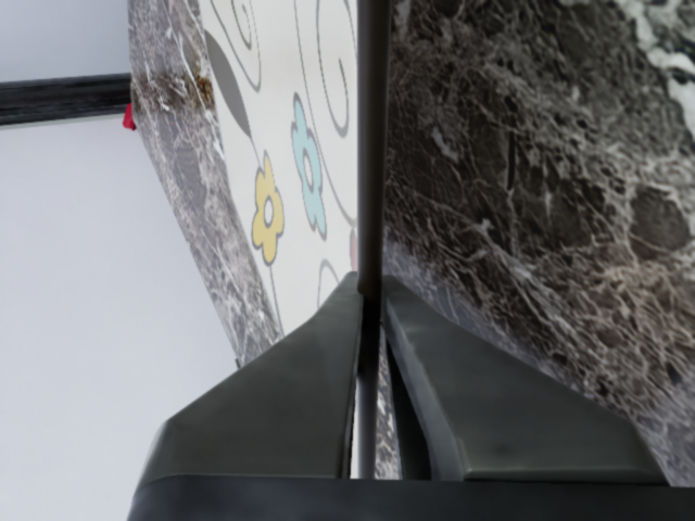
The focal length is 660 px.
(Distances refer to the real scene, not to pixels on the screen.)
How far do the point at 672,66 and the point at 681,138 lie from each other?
0.015 m

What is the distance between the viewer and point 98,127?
697 mm

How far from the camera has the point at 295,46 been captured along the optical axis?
0.175m

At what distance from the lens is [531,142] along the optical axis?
180 mm

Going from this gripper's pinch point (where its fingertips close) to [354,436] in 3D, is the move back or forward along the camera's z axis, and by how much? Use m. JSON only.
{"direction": "forward", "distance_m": 0.058}

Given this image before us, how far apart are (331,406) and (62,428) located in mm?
460

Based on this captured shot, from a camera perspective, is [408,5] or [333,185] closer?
[333,185]

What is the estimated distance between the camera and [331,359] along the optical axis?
0.085 m

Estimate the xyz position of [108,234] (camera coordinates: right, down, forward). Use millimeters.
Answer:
(-220, -23, 601)

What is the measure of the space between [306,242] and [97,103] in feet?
1.813

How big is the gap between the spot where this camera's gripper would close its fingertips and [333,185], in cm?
4.2

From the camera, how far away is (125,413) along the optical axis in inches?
19.24

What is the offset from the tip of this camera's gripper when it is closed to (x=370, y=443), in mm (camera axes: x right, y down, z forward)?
(0, 34, 10)

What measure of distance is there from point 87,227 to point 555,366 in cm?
51.3

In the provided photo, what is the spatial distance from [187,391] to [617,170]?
16.56 inches

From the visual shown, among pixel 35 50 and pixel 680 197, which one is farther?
pixel 35 50

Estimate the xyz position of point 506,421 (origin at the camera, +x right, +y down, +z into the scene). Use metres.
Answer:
(0.016, 0.017, 0.067)

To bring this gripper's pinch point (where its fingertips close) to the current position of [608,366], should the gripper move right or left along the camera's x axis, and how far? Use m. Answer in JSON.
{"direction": "right", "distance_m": 0.063}

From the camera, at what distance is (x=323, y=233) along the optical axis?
19.8 cm

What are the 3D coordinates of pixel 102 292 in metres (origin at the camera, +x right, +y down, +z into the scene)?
(-0.208, 0.027, 0.557)

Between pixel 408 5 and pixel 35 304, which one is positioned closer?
pixel 408 5

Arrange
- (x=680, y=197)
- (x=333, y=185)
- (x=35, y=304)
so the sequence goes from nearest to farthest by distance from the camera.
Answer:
1. (x=680, y=197)
2. (x=333, y=185)
3. (x=35, y=304)

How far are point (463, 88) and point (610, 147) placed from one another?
5.8 cm

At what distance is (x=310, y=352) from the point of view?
88mm

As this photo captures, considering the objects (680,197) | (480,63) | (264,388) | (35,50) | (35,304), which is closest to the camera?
(264,388)

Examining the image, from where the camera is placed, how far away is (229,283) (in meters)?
0.472

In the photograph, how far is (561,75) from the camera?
16.5 centimetres
